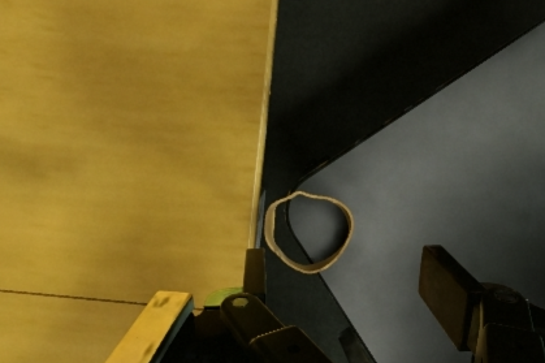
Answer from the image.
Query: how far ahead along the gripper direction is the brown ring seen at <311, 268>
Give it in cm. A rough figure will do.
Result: 3 cm.
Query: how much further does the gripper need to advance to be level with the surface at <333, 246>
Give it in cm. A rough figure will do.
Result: 4 cm.
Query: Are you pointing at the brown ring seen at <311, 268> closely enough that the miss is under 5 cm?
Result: Yes.
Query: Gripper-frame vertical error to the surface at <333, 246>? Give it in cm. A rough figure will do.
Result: 1 cm down.
